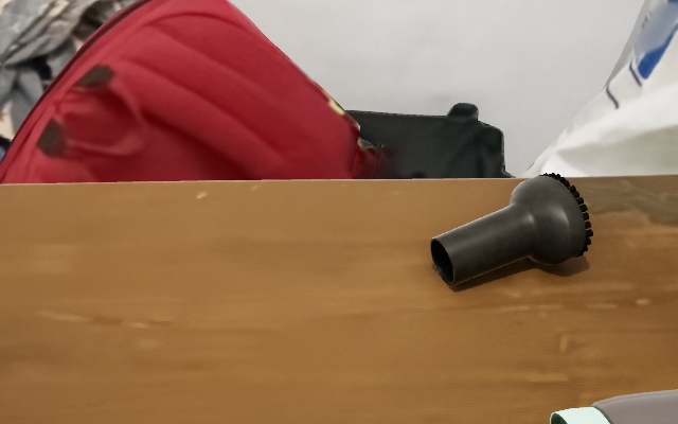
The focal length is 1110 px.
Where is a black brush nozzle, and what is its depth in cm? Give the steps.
Location: (533, 233)
Edges: (435, 267), (585, 204)
Span in the image = sqrt((585 - 435)^2 + (267 - 204)^2) = 163 px
Physical span ≈ 10.0 cm
Depth = focal length * physical span / span in the image = 1110 * 10.0 / 163 = 68.1 cm
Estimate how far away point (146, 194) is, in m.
0.777
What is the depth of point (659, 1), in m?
0.952
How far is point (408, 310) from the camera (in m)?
0.671
